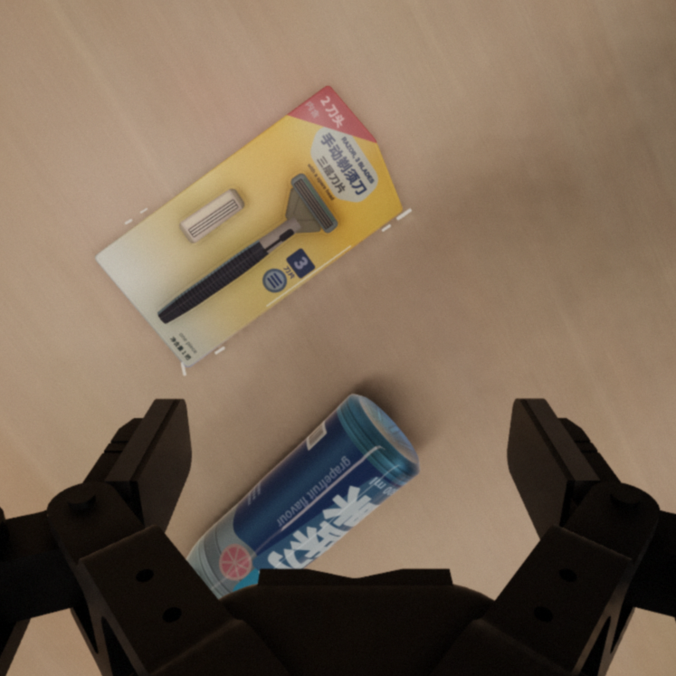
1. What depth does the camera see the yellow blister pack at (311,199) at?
~35.5 centimetres.
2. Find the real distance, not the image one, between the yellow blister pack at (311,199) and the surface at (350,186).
~2.9 centimetres.
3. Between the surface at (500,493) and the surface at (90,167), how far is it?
~36.3 centimetres.
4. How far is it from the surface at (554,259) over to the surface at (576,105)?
~9.9 centimetres.
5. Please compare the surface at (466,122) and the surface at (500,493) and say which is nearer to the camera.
The surface at (466,122).
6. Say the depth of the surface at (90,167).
~35.3 centimetres.
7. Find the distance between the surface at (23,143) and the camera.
~34.7 centimetres.
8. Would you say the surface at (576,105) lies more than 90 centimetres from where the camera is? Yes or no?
No.
